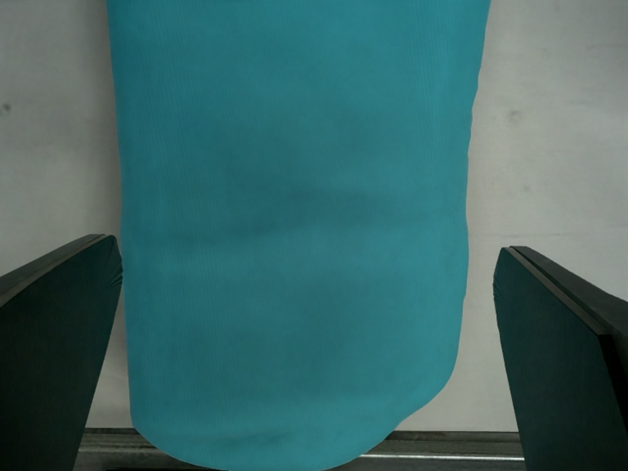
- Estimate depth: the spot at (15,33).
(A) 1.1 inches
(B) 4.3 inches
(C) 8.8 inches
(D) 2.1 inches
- (C) 8.8 inches
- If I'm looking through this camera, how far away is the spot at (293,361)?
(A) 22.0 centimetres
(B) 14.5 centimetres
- (A) 22.0 centimetres
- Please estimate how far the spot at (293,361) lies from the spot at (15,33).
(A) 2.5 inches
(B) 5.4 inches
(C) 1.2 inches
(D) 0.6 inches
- (B) 5.4 inches
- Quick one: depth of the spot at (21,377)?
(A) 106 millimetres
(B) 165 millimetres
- (A) 106 millimetres
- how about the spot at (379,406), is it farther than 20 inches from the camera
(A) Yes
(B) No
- (B) No
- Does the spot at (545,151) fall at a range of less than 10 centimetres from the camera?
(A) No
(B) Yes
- (A) No
